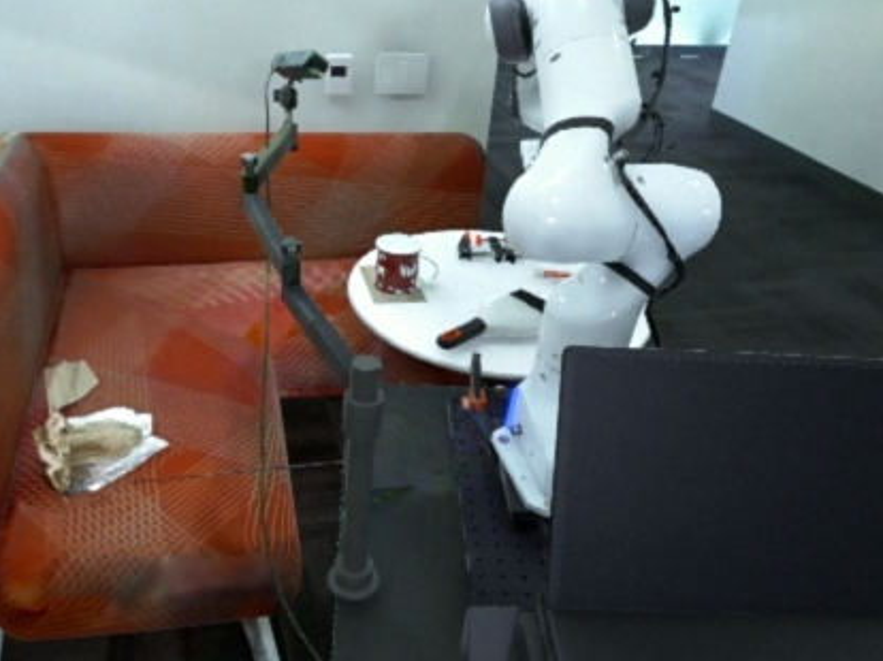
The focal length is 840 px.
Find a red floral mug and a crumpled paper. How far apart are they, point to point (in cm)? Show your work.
Red floral mug: at (399, 254), depth ≈ 161.1 cm
Crumpled paper: at (75, 448), depth ≈ 162.3 cm
Gap across the image ≈ 72.6 cm
Depth gap = 162.3 − 161.1 = 1.2 cm
Straight-line distance = √(gap across the image² + depth gap²) = √(72.6² + 1.2²) = 72.6 cm
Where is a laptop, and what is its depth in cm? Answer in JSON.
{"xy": [692, 529], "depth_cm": 73.4}
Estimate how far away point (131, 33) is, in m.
2.327
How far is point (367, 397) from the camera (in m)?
0.816
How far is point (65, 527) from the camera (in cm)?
146.6
